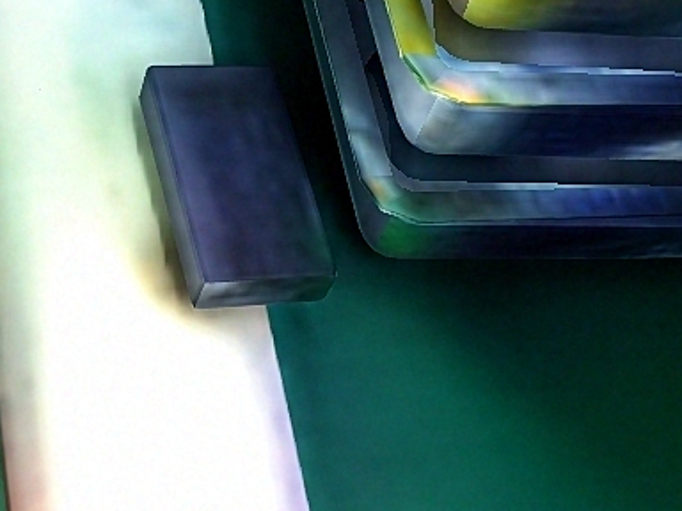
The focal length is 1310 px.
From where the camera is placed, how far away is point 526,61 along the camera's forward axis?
20.8 centimetres

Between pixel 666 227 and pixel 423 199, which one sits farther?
pixel 666 227

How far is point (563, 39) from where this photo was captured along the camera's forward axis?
210 millimetres

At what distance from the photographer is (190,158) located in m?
0.228

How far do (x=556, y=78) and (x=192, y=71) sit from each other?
0.068 meters

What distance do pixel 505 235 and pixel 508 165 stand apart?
0.042 ft

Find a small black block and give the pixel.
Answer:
(222, 238)

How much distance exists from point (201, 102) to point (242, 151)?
1.2 centimetres

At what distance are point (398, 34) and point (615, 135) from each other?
0.043 metres

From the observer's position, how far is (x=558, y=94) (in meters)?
0.205

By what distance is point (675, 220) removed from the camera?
242 millimetres

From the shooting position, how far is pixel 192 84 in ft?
0.774

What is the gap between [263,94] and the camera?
23.9cm

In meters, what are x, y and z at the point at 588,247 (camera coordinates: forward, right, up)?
(0.243, 0.046, 0.001)

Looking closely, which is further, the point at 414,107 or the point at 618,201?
the point at 618,201

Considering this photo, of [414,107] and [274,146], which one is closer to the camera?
[414,107]

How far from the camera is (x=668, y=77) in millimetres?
213

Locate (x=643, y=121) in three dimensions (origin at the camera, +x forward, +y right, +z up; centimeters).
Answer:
(21.7, 5.1, 2.2)
